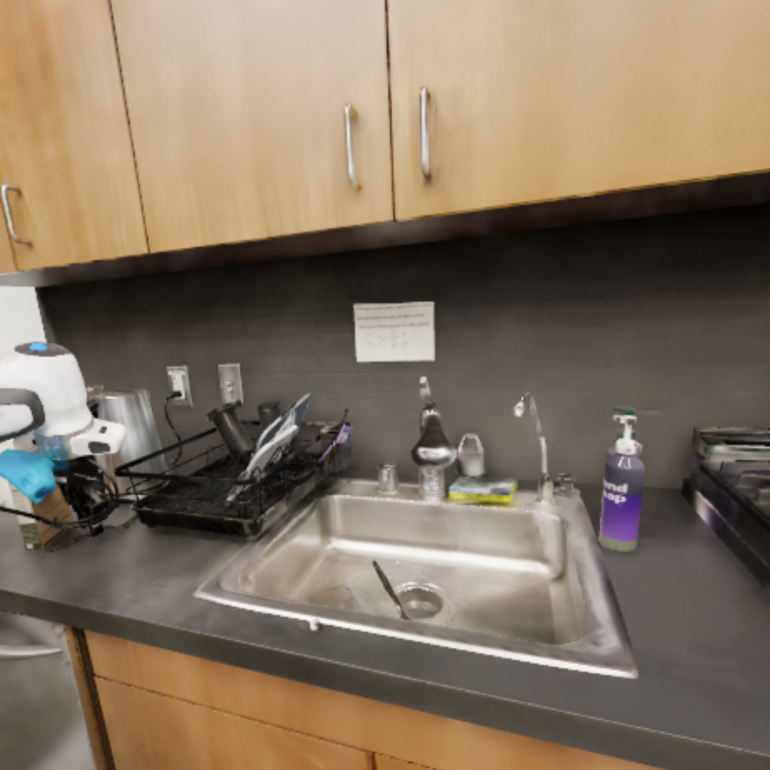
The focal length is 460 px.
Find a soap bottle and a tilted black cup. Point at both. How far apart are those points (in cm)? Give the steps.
Soap bottle: pixel (625, 460), depth: about 66.6 cm
Tilted black cup: pixel (235, 435), depth: about 106.3 cm
Gap across the image: about 66.0 cm
Depth gap = 106.3 - 66.6 = 39.7 cm
Straight-line distance = sqrt(gap across the image^2 + depth gap^2) = sqrt(66.0^2 + 39.7^2) = 77.0 cm
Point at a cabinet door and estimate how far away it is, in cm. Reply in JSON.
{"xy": [72, 150], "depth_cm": 83.4}
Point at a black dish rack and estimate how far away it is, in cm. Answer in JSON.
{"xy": [252, 519], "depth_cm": 77.0}
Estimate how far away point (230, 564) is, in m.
0.728
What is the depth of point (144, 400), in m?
1.032
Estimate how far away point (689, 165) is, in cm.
54.7
